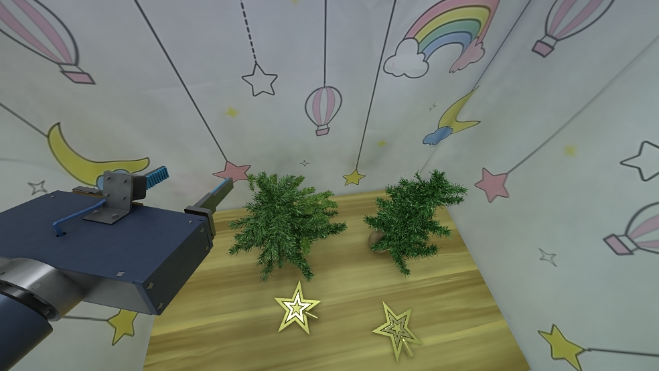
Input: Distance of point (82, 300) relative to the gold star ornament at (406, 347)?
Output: Around 26.8 inches.
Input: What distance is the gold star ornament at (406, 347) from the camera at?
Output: Around 22.3 inches.
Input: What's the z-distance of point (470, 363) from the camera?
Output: Around 22.5 inches.
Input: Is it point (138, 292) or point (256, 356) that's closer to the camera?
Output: Point (138, 292).
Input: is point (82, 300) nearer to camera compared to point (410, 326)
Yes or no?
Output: Yes.
